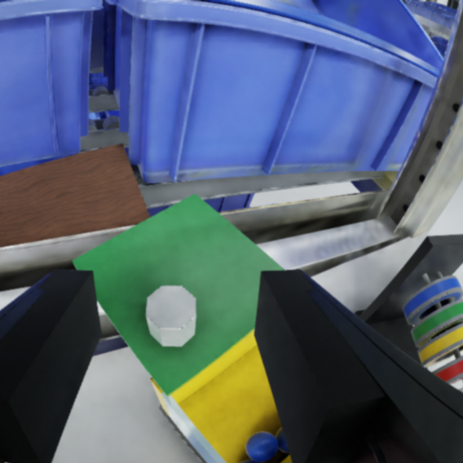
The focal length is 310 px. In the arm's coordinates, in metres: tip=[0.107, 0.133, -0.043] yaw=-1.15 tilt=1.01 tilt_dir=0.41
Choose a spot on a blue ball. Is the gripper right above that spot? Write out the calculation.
Blue ball: at (260, 444)
Where the gripper would land: (179, 358)
Error right in the picture: about 0.041 m
Error up in the picture: about -0.035 m
Picture right, in the arm's axes = (cos(yaw), sin(yaw)) = (cos(-1.15), sin(-1.15)) = (0.408, -0.913)
Picture up, in the arm's axes = (-sin(yaw), cos(yaw)) = (0.913, 0.408)
Move = error right * picture right + error up * picture up = 0.041 * (0.408, -0.913) + (-0.035) * (0.913, 0.408) = (-0.015, -0.052) m
Goal = tip + move = (0.107, 0.133) + (-0.015, -0.052) = (0.092, 0.081) m
Length of the move = sqrt((-0.015)^2 + (-0.052)^2) = 0.054 m
Lined up (within 0.02 m)? 0.054 >= 0.02, so no
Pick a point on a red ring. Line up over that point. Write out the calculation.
Red ring: at (455, 372)
Where the gripper would land: (179, 358)
Error right in the picture: about 0.154 m
Error up in the picture: about -0.023 m
Picture right, in the arm's axes = (cos(yaw), sin(yaw)) = (cos(-1.15), sin(-1.15)) = (0.408, -0.913)
Picture up, in the arm's axes = (-sin(yaw), cos(yaw)) = (0.913, 0.408)
Move = error right * picture right + error up * picture up = 0.154 * (0.408, -0.913) + (-0.023) * (0.913, 0.408) = (0.042, -0.150) m
Goal = tip + move = (0.107, 0.133) + (0.042, -0.150) = (0.149, -0.017) m
Length of the move = sqrt(0.042^2 + (-0.150)^2) = 0.156 m
Lined up before moving (within 0.02 m)? 0.156 >= 0.02, so no
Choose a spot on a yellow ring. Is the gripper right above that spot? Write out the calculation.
Yellow ring: at (434, 354)
Where the gripper would land: (179, 358)
Error right in the picture: about 0.149 m
Error up in the picture: about -0.007 m
Picture right, in the arm's axes = (cos(yaw), sin(yaw)) = (cos(-1.15), sin(-1.15)) = (0.408, -0.913)
Picture up, in the arm's axes = (-sin(yaw), cos(yaw)) = (0.913, 0.408)
Move = error right * picture right + error up * picture up = 0.149 * (0.408, -0.913) + (-0.007) * (0.913, 0.408) = (0.054, -0.139) m
Goal = tip + move = (0.107, 0.133) + (0.054, -0.139) = (0.161, -0.006) m
Length of the move = sqrt(0.054^2 + (-0.139)^2) = 0.149 m
Lined up (within 0.02 m)? 0.149 >= 0.02, so no
